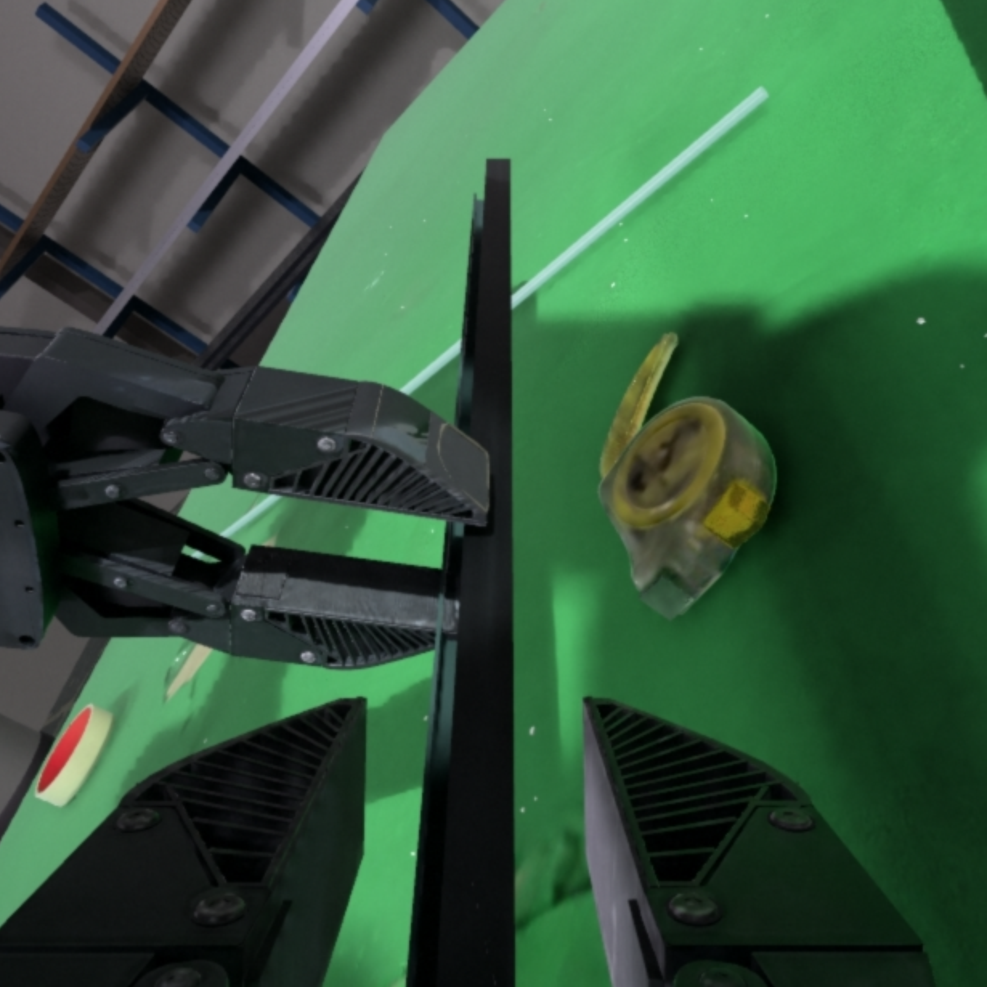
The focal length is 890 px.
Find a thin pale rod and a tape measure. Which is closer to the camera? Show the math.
Thin pale rod: pixel (668, 169), depth ≈ 51.4 cm
Tape measure: pixel (657, 472), depth ≈ 31.4 cm
Compare the depths: 31.4 < 51.4
Answer: tape measure
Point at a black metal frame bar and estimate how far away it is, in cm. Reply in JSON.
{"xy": [446, 913], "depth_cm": 16.5}
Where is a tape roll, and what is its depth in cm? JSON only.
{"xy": [92, 719], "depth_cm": 75.2}
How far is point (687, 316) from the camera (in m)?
0.418
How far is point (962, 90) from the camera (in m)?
0.355
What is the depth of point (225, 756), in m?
0.124
